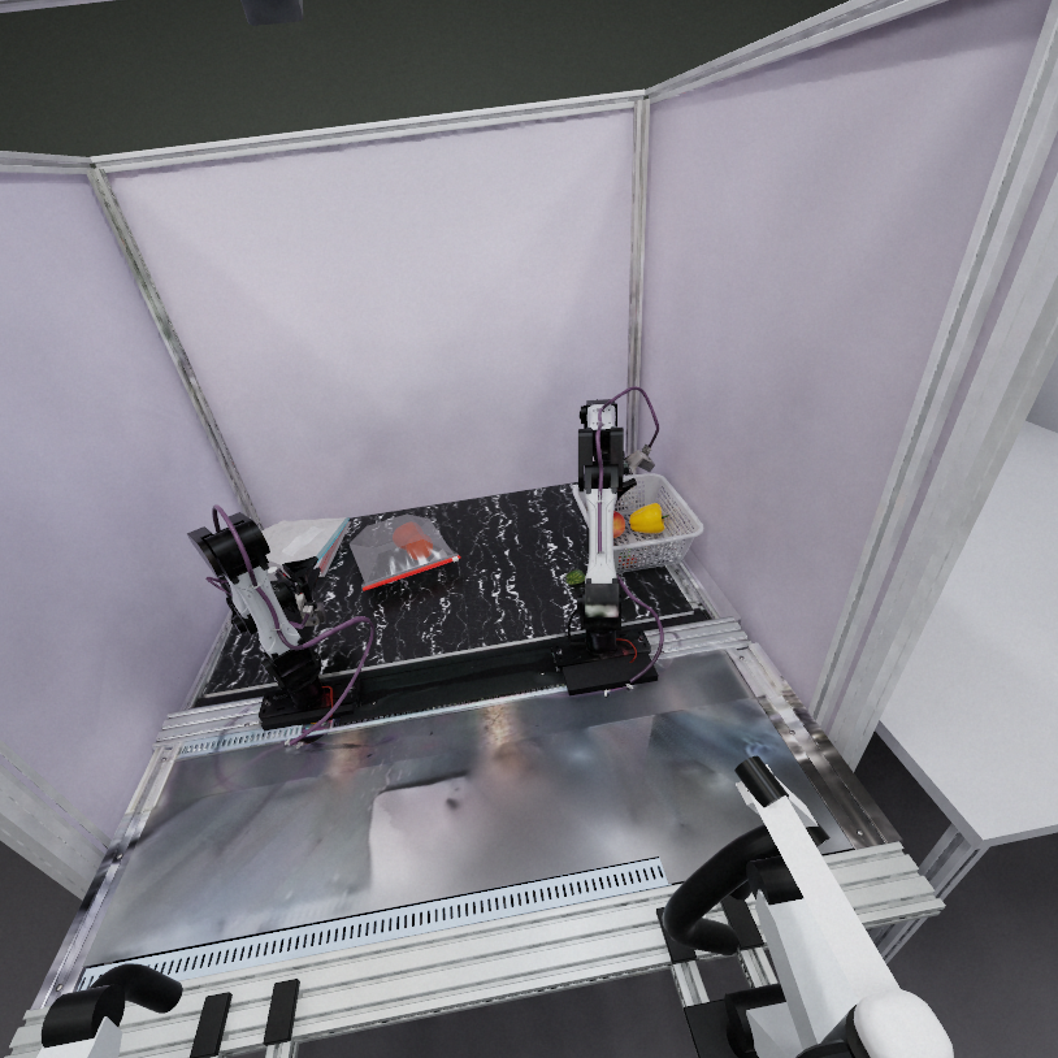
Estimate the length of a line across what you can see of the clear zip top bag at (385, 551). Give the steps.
Real span ≈ 24.3 cm
Opposite edges: (356, 561), (440, 534)
Apparent span = √((440 - 356)² + (561 - 534)²) = 88 px
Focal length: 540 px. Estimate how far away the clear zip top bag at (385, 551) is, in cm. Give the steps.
Depth = focal length × real span / apparent span = 540 × 24.3 / 88 = 149.1 cm
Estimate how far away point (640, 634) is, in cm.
116.9
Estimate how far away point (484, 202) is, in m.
1.324
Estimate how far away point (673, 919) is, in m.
0.576
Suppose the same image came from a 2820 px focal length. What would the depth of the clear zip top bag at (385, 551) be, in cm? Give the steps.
Depth = focal length × real span / apparent span = 2820 × 24.3 / 88 = 778.7 cm
